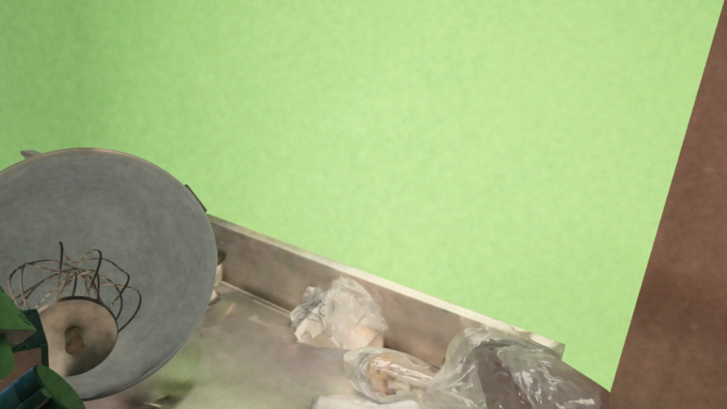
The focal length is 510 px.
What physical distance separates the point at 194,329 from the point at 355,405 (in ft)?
0.946

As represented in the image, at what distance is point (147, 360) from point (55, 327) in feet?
0.456

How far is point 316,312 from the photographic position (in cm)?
104.9

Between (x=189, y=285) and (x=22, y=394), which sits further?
(x=189, y=285)

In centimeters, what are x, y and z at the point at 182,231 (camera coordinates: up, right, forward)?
(-4.7, -31.6, 88.7)

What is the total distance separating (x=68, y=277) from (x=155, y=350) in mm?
277

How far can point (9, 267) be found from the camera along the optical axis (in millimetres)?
924

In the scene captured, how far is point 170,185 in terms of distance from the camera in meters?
0.802

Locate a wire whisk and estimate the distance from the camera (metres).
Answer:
(92, 337), 0.766 metres

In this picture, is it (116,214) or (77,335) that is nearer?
(77,335)

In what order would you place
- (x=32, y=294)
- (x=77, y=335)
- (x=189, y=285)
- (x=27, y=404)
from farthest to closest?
(x=32, y=294), (x=189, y=285), (x=77, y=335), (x=27, y=404)

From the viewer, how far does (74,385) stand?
72.7 cm

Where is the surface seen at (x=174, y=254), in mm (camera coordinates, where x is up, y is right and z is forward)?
(-93, -352, 942)

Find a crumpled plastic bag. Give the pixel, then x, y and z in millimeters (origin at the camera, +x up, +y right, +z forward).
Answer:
(319, 320), at (-238, -91, 1037)

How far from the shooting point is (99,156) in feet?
2.422

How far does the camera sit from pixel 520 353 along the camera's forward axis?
0.800 m

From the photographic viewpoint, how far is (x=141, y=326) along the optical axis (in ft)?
3.053

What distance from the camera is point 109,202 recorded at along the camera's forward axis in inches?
38.71

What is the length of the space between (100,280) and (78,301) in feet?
0.964
